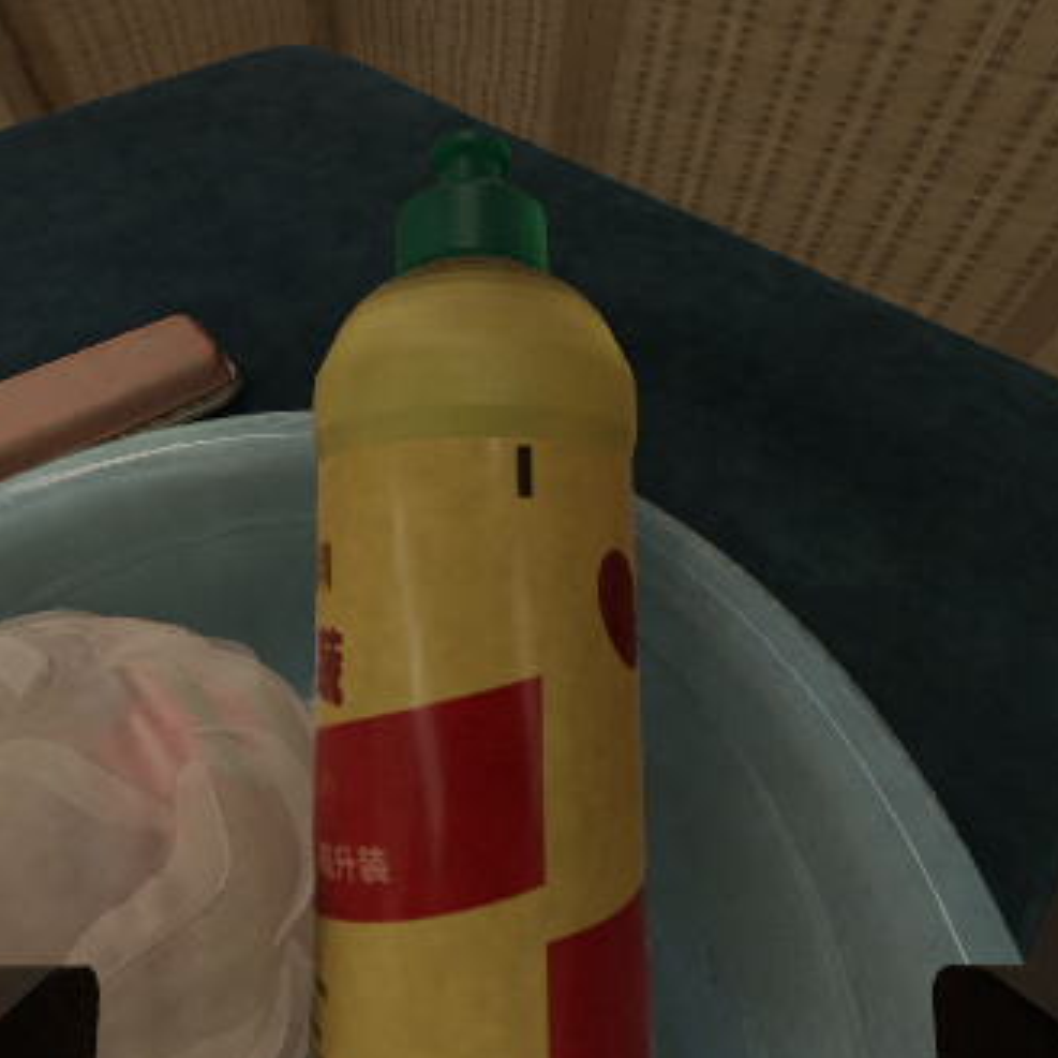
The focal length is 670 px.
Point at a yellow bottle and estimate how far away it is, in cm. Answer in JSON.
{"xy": [538, 1056], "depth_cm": 9.5}
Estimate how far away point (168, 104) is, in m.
0.52
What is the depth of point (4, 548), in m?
0.16
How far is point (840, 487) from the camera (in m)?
0.29
